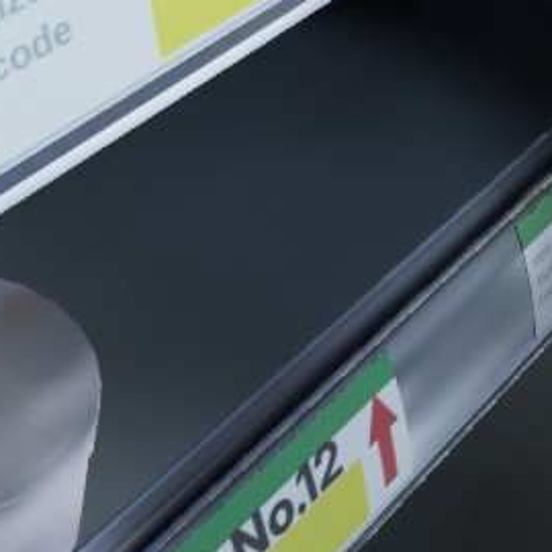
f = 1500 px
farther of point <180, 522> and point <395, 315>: point <395, 315>
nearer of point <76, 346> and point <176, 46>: point <176, 46>
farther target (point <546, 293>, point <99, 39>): point <546, 293>
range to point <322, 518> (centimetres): 32.6
